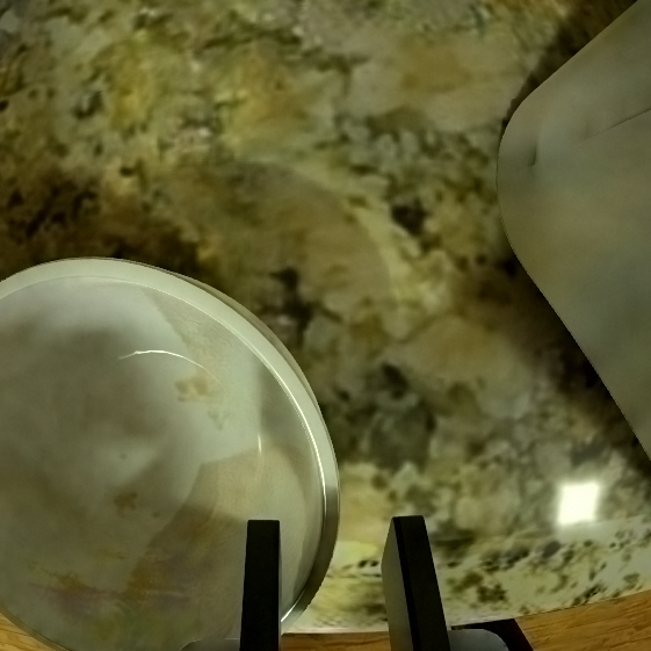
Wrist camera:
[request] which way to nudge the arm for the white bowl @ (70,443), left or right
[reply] left
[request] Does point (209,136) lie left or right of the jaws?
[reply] left
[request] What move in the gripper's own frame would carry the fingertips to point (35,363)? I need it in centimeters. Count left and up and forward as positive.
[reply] [9, 1, 5]
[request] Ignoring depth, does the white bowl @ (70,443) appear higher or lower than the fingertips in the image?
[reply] higher
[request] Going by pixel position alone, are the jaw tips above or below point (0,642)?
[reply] above
